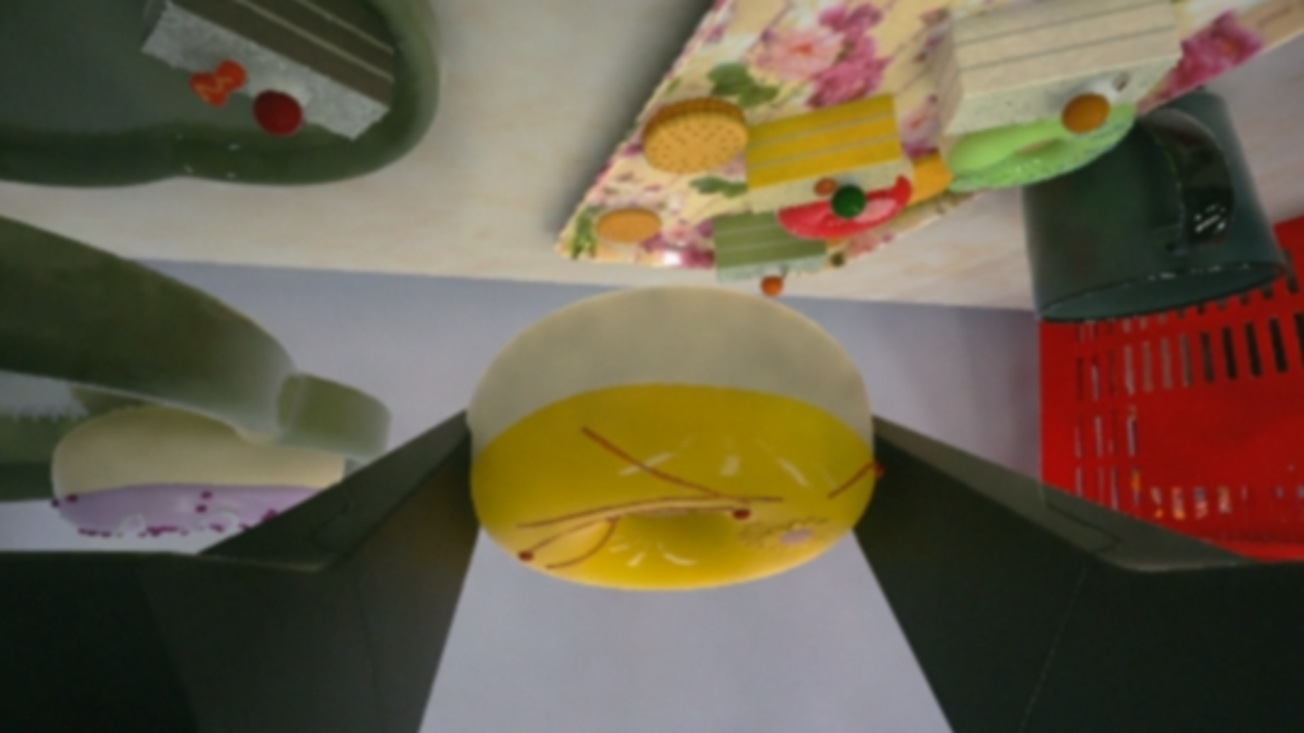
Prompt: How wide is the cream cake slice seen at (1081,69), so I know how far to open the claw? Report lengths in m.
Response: About 0.05 meters

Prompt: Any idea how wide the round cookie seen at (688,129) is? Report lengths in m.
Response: About 0.05 meters

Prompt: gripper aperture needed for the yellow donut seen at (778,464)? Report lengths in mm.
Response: About 57 millimeters

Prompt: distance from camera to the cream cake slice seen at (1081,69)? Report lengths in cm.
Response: About 21 centimeters

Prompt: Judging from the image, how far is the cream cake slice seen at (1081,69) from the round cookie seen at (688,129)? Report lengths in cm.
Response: About 14 centimeters

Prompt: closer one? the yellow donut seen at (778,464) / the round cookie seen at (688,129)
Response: The yellow donut

